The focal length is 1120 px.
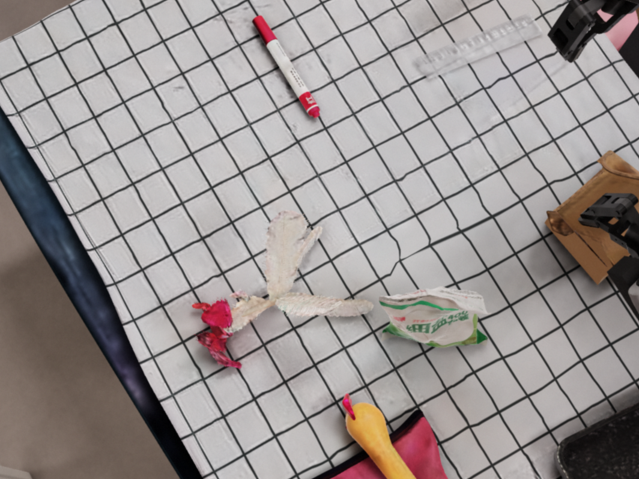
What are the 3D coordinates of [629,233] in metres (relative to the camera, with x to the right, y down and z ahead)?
(0.321, -0.006, 1.163)

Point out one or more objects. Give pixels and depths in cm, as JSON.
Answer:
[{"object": "clear ruler", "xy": [436, 61], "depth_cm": 134.8}, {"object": "orange rubber chicken", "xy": [370, 431], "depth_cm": 119.3}]

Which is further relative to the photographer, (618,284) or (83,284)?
(83,284)

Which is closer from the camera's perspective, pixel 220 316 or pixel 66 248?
pixel 220 316

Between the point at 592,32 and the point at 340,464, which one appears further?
the point at 340,464

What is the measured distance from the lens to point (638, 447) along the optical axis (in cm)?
123.8

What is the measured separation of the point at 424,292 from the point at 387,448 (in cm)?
18.4

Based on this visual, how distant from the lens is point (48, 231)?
1.286 metres

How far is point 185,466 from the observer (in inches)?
48.20

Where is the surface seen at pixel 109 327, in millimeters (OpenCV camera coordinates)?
(-237, 99, 1260)

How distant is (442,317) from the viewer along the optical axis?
1181 mm

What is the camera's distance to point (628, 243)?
116.7 cm

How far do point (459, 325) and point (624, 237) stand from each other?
19.6 cm

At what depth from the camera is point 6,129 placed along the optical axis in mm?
1315

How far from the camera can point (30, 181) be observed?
1.300 meters

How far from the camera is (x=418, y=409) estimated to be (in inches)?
48.48

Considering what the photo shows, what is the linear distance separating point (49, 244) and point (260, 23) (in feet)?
1.182

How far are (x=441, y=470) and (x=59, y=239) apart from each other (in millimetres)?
502
